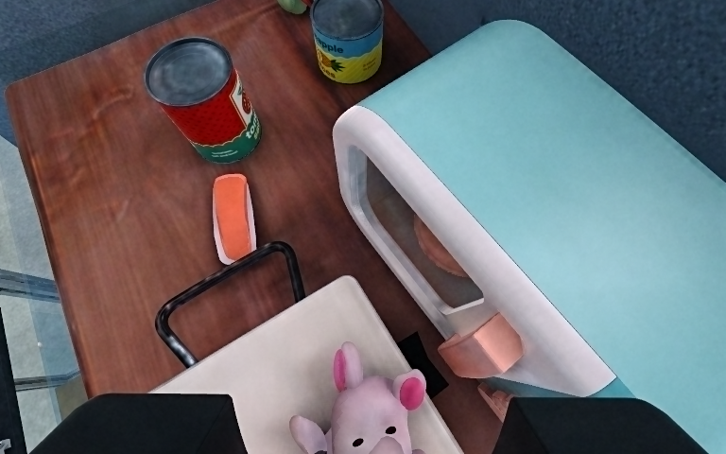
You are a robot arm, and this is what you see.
Let me check the distance from the pink pig plush located at (x=367, y=400) to the point at (x=543, y=138). (Unit: millimetres)
=> 125 millimeters
Let me check the distance from the point at (x=428, y=131) to the point at (x=120, y=334). (Unit: millimetres)
=> 274 millimeters
Let me check the distance from the point at (x=547, y=357) to the point at (x=546, y=317). (Unit: millimetres)
=> 15 millimeters
Let me check the distance from the point at (x=200, y=45) to the point at (x=426, y=336). (Unit: millimetres)
=> 277 millimeters
At what distance from the camera does the point at (x=426, y=336) appear, in millimetres?
=> 261 millimeters
Give the depth of the pink pig plush located at (x=367, y=400) relative to the camera. (Unit: millimetres)
=> 129 millimeters
